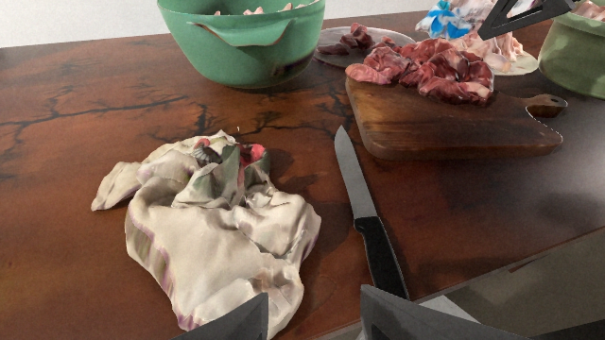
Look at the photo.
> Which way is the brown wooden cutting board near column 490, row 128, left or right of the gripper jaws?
Right
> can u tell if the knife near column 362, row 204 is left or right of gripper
Right
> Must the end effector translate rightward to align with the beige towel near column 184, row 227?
No
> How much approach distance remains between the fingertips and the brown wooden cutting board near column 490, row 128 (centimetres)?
~23.6 centimetres
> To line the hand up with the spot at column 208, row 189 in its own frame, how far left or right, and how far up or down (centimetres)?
8.5 centimetres to the left, then 3.0 centimetres up
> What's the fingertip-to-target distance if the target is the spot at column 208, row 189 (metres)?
~0.142 metres
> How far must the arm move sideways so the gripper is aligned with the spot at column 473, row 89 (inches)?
9.8 inches to the right
